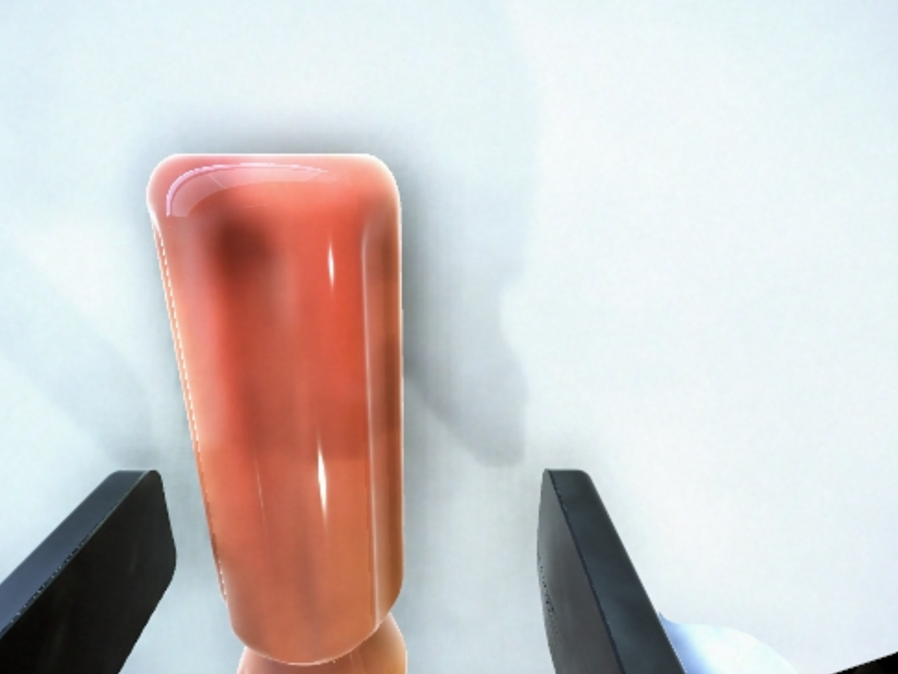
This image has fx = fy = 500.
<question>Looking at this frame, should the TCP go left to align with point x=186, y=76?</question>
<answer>Yep</answer>
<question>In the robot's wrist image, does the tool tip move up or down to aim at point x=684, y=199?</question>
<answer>up</answer>
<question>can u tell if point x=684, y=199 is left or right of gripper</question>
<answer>right</answer>
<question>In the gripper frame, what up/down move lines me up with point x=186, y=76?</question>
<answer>6.8 cm up</answer>
